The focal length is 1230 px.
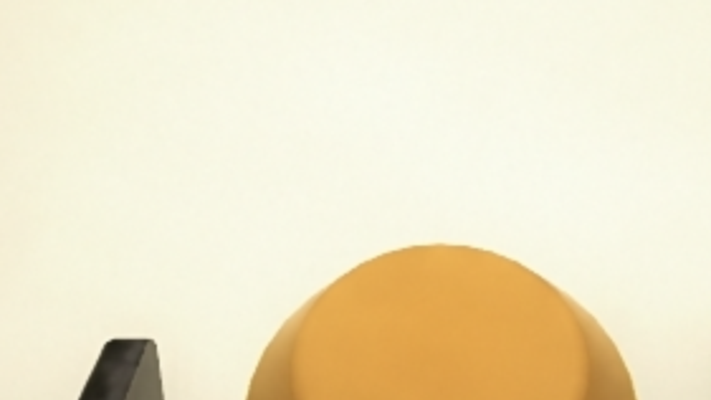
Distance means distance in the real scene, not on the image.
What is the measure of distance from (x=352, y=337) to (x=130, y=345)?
0.042 metres

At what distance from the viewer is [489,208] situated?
23.6 centimetres

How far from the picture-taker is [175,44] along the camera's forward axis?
271 millimetres

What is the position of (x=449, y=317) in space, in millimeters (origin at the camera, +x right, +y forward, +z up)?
(11, 144, -14)

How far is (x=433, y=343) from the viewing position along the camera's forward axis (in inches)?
5.56

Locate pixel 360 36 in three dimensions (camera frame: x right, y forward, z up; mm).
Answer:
(1, 270, 36)

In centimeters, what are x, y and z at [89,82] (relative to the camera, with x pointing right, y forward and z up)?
(-5.6, 26.5, 2.5)

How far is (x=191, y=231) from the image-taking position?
0.237m

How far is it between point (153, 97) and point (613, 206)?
98mm

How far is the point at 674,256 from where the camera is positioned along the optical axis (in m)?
0.226

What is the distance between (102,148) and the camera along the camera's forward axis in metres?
0.252

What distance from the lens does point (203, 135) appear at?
253 mm

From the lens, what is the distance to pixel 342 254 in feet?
0.757

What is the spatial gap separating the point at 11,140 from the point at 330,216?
69 millimetres

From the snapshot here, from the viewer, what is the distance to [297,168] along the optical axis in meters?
0.246
